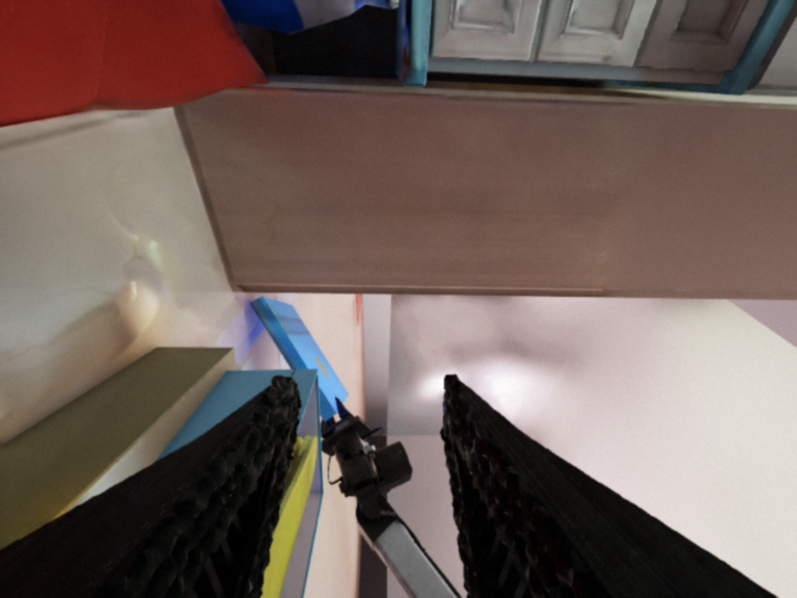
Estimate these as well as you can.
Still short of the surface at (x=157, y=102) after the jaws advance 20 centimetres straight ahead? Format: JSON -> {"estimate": true}
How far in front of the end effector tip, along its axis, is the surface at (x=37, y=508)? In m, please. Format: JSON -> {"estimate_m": 0.053}
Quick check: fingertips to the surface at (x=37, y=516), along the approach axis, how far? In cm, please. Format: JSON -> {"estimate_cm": 4.8}
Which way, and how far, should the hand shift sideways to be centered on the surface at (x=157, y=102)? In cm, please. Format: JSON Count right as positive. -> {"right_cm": -24.0}
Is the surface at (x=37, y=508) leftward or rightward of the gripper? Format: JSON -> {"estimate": "left"}
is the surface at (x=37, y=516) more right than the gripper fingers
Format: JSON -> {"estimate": false}
